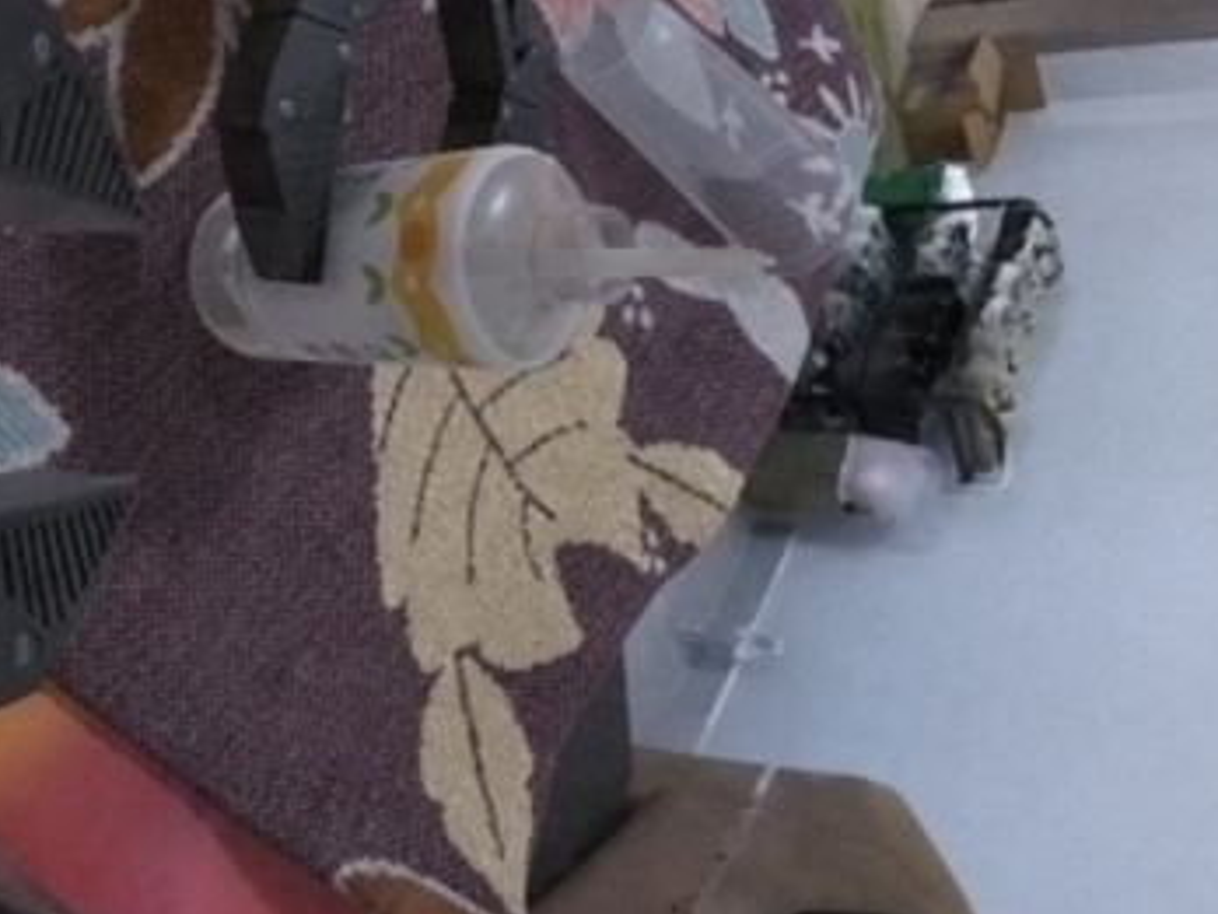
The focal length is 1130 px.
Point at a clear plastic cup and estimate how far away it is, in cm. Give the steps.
Position in the image: (708, 106)
Endpoints: (661, 173), (755, 81)
Apparent size = √((755 - 661)² + (173 - 81)²) = 132 px
Physical size ≈ 6.7 cm
Depth = focal length × physical size / apparent size = 1130 × 6.7 / 132 = 57.4 cm
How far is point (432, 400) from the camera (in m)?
0.475
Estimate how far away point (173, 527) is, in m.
0.364
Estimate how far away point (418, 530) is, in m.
0.462
